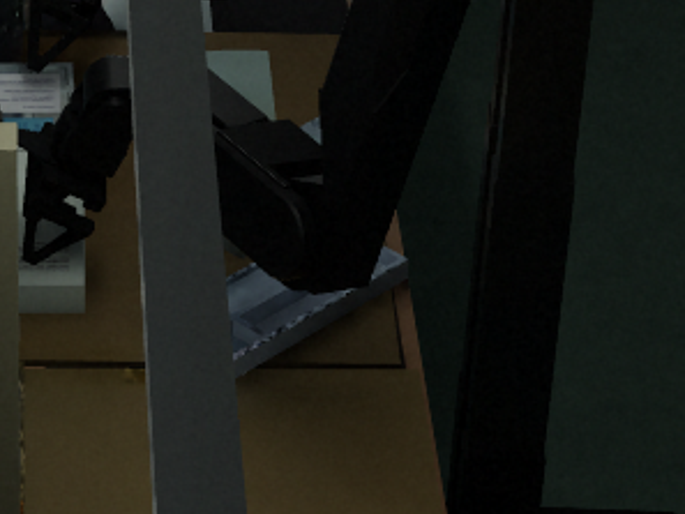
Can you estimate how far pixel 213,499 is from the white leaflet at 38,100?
1.89 m

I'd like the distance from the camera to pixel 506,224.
3.19 m

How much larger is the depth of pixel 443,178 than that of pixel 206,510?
3.21 m

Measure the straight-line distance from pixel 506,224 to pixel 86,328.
0.41 m

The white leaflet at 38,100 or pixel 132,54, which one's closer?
pixel 132,54

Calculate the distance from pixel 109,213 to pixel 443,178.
1.52 m

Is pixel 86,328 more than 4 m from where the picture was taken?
no

